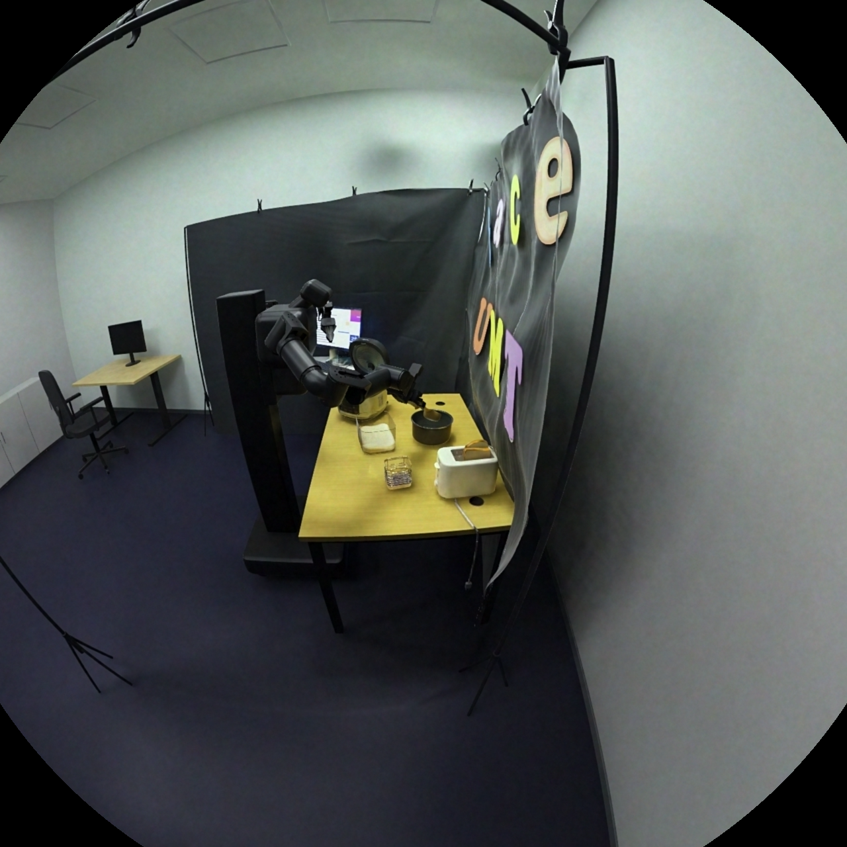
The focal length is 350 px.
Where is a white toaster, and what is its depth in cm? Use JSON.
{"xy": [457, 482], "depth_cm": 126.7}
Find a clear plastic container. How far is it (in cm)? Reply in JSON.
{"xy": [386, 437], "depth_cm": 155.1}
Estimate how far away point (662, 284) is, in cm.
91.1
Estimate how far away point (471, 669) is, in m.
1.312
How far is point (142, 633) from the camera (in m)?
1.200
